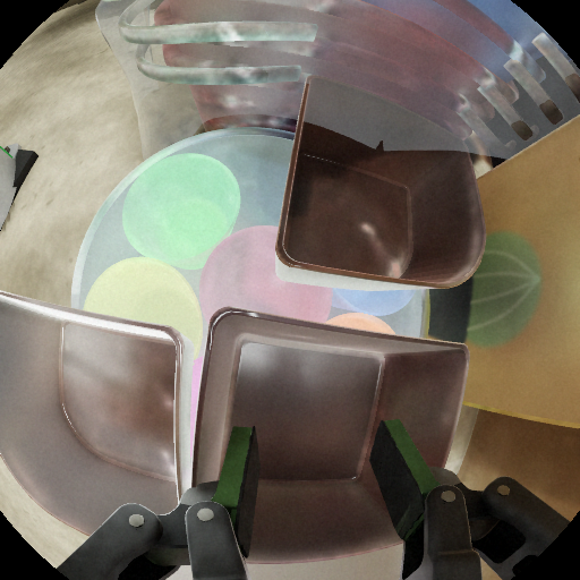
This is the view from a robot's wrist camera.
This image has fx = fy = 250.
The brown insert @ (338, 221) is how far from the point at (508, 340)?
11.2 cm
Range to the brown insert @ (338, 221)?
14.0 cm
Could you work out the distance between the point at (381, 389) and the point at (266, 500)?
8.8 cm
What's the depth to the point at (508, 340)?
8.5 cm
